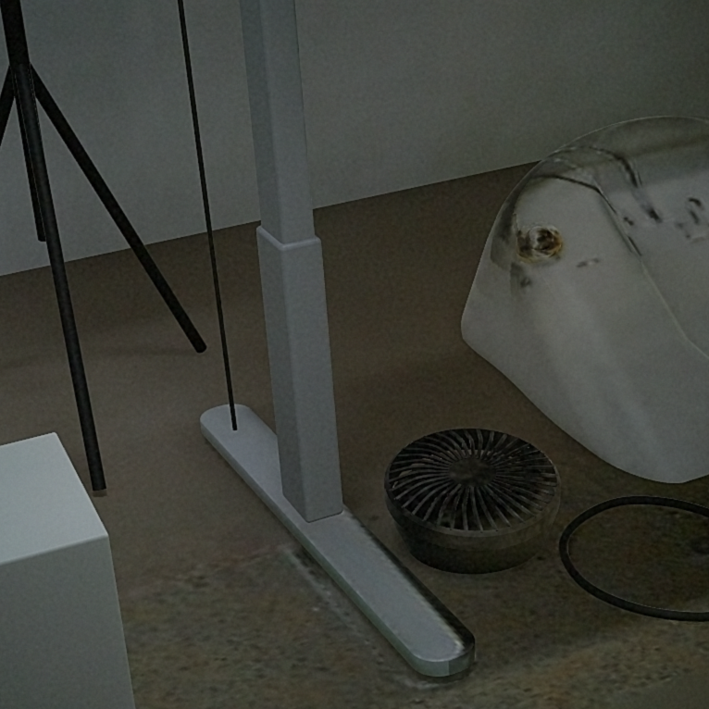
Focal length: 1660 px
Please estimate how far the point at (662, 49) lies from the point at (7, 390). Give it in centimetres. Digits only.

148

Using depth, how far is the floor fan seen at (485, 503) from the point at (533, 382)? Give it in centimetres. Digits only.

36

Quick sanity check: the floor fan seen at (485, 503) more than 300 centimeters out from the camera? Yes or no?

no

Report the depth value at the point at (662, 49). Give it in centimetres. Digits only.

319

Is the camera more than 400 centimeters away from the point at (155, 428)? Yes or no?

no

Roughly how far is the point at (366, 93) from the point at (218, 150) in the actual scene? Give it in centimetres. Digits only.

29

distance camera the point at (150, 323)
Give it in centimetres. Digits only.

261

At what distance from the camera does the point at (218, 150) appear? Give it in centimetres. Digits only.

291

